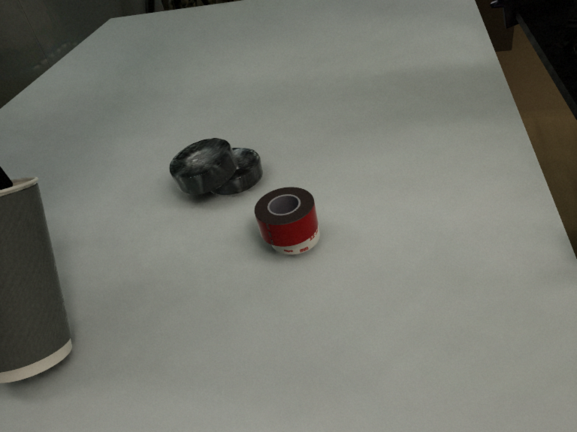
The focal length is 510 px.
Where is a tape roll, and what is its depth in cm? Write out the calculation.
Pixel: (291, 219)
Endpoints: (257, 222), (316, 211)
Span in the image = √((316 - 257)² + (222 - 211)²) = 60 px
True span ≈ 5.1 cm
Distance from the camera = focal length × true span / span in the image = 510 × 5.1 / 60 = 43.4 cm
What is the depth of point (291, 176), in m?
0.558
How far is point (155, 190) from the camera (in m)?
0.583
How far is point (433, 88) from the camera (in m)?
0.661
